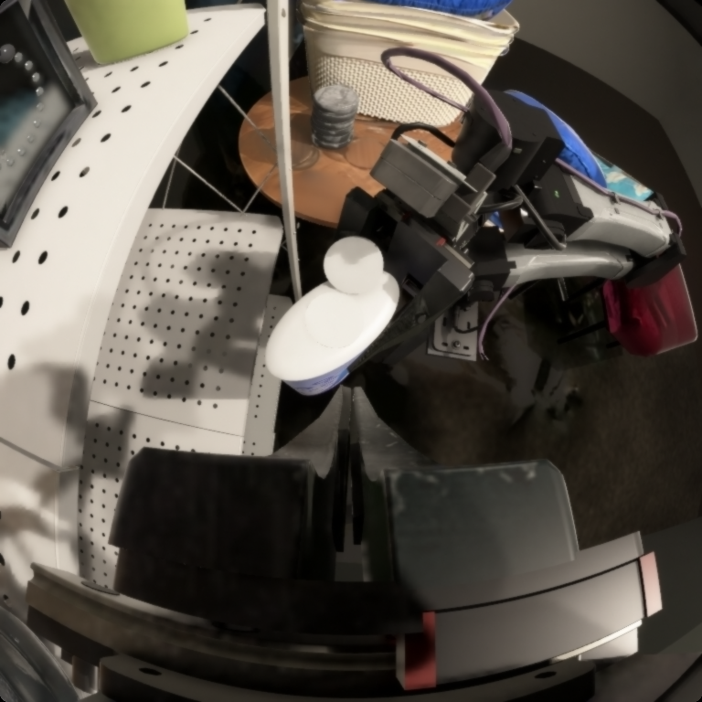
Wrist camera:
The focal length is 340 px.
closest to cam between the blue bottle seen at column 345, row 310 and pixel column 611, row 215? Answer in a sentence.
Answer:
Of the blue bottle seen at column 345, row 310 and pixel column 611, row 215, the shallower in depth is the blue bottle seen at column 345, row 310.
Pixel column 345, row 136 — depth? Answer in a sentence.
Answer:
Seen from the camera, pixel column 345, row 136 lies at a depth of 55.5cm.
Which lies at the greater depth: pixel column 354, row 322 or the cream basket seen at column 502, row 26? Answer in a sentence.
Answer:
Between the cream basket seen at column 502, row 26 and pixel column 354, row 322, the one that lies farther from the camera is the cream basket seen at column 502, row 26.
Depth of pixel column 30, row 168 from the viewer? Tell me briefly.
Answer:
Pixel column 30, row 168 is at a depth of 11.2cm.
Is it the case that pixel column 467, row 138 is closer to the camera than pixel column 452, row 89? (yes/no)
Answer:
Yes
Compute the depth of pixel column 541, row 119 in camera coordinates. Answer in a sentence.
Answer:
Looking through the camera, pixel column 541, row 119 is about 17.5cm away.
